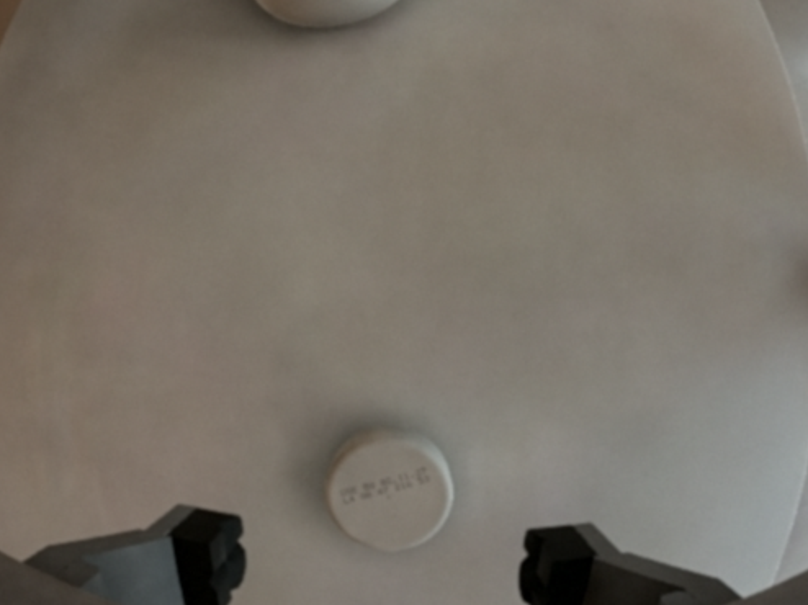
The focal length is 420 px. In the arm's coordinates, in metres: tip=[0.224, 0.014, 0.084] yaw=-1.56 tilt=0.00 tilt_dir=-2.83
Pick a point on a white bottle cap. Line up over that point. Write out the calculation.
White bottle cap: pixel (408, 502)
Going straight down, the gripper lands at: (386, 494)
Offset right in the picture ≈ 0.007 m
Offset up in the picture ≈ -0.002 m
Picture right, in the arm's axes = (cos(yaw), sin(yaw)) = (cos(-1.56), sin(-1.56)) = (0.011, -1.000)
Picture up, in the arm's axes = (-sin(yaw), cos(yaw)) = (1.000, 0.011)
Move = offset right × picture right + offset up × picture up = 0.007 × (0.011, -1.000) + (-0.002) × (1.000, 0.011) = (-0.002, -0.007) m
Target = tip + move = (0.224, 0.014) + (-0.002, -0.007) = (0.222, 0.007) m
Length of the move = √((-0.002)² + (-0.007)²) = 0.007 m
Lined up to begin with (within 0.02 m)? 0.007 < 0.02, so yes
